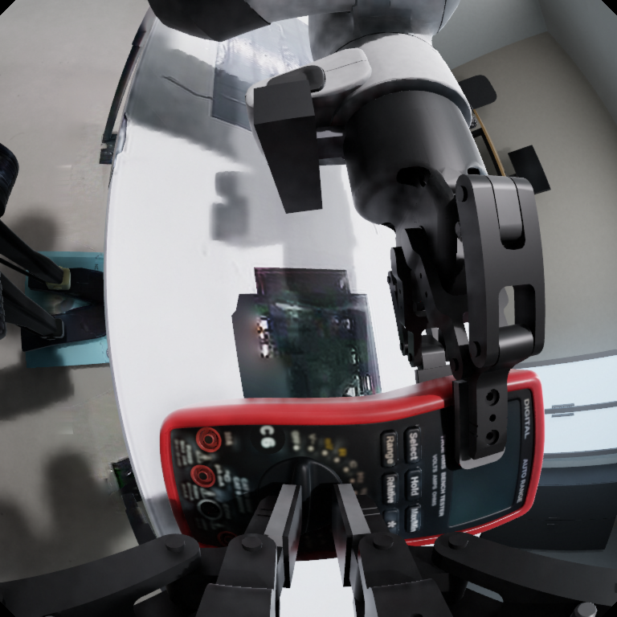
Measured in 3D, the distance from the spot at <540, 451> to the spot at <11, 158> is 21 in.
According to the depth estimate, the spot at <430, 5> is 4 in from the camera.
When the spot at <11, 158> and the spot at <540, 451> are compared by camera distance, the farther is the spot at <11, 158>.
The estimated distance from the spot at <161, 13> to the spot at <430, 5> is 6 in.
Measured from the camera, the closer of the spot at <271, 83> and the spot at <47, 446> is the spot at <271, 83>.
